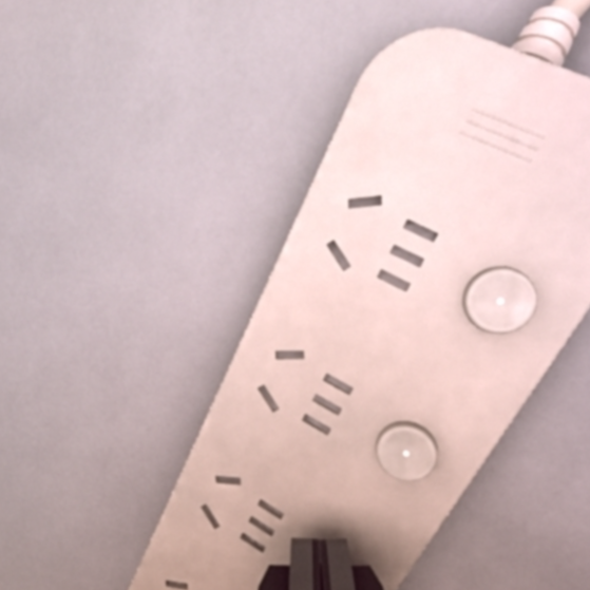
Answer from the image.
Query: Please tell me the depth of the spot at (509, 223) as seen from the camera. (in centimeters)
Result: 8.8 cm
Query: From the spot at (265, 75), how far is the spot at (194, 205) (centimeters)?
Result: 4.7 cm
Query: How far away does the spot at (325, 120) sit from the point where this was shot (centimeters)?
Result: 12.7 cm
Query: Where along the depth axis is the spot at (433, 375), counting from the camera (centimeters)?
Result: 9.5 cm
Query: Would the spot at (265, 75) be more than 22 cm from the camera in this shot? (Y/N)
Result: N
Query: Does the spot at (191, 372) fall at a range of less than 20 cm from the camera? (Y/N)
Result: Y
